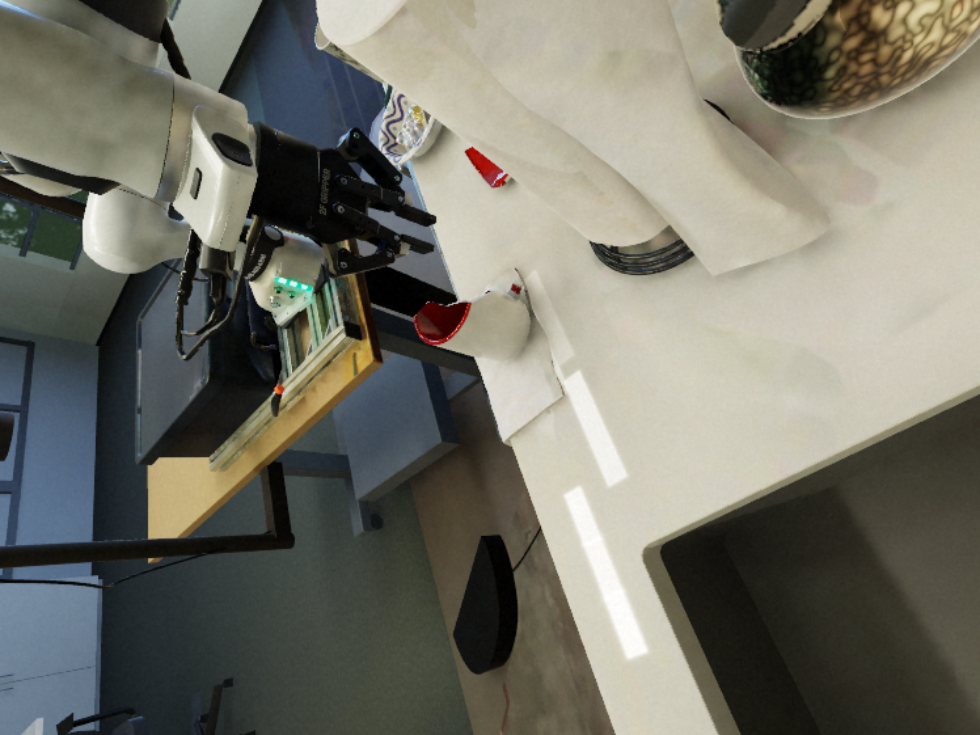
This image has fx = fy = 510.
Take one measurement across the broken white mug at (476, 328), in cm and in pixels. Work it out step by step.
Physical size: about 12.7 cm
Endpoints: (424, 341), (529, 316)
Apparent size = sqrt((529 - 424)^2 + (341 - 316)^2) = 108 px
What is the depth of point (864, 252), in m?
0.399
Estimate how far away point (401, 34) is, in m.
0.267
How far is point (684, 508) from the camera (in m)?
0.463
